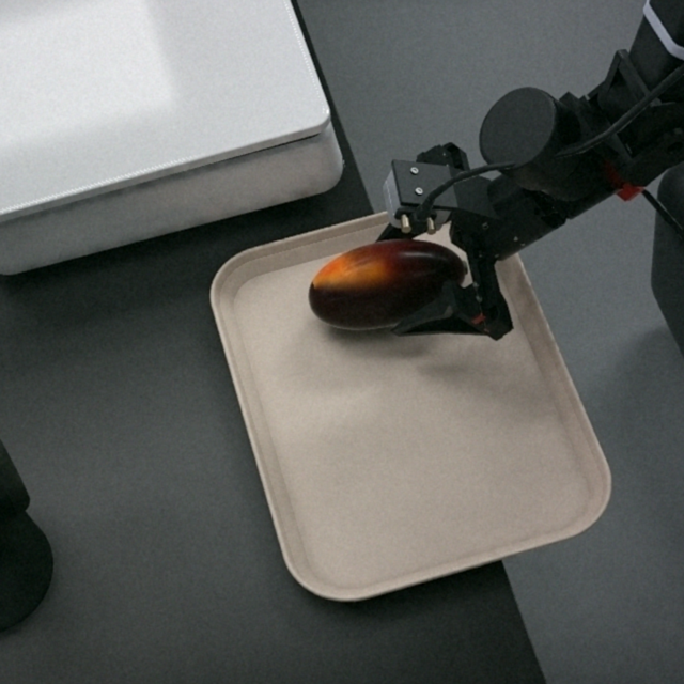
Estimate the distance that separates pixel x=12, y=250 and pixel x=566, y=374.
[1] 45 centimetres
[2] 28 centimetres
1
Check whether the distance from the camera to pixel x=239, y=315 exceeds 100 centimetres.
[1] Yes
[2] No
1
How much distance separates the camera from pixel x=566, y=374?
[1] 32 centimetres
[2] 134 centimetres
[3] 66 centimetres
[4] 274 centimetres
2
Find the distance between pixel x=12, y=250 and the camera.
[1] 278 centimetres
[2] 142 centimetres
2
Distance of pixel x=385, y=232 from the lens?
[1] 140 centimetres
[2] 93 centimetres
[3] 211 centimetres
1
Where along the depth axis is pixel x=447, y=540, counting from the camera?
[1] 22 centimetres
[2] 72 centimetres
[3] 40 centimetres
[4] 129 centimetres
4
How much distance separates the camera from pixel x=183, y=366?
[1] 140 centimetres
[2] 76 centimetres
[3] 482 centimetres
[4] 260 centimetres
1
